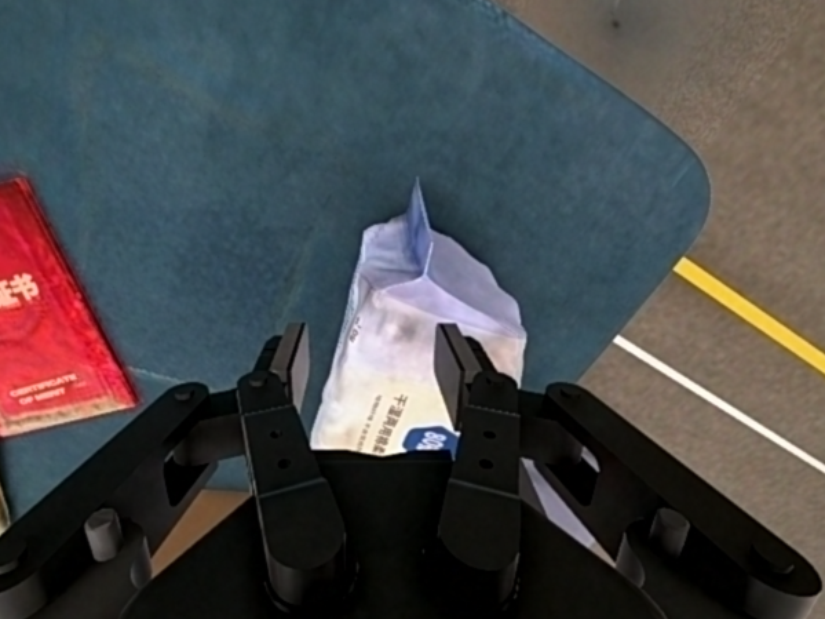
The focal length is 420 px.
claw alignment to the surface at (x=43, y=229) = Left: 25.6 cm and up: 0.4 cm.
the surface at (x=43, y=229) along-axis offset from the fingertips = 19.3 cm.
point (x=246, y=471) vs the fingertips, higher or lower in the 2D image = Lower.
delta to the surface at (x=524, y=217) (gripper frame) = Right: 12.3 cm, up: 1.5 cm and forward: 18.5 cm.
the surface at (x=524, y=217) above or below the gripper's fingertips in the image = Above.
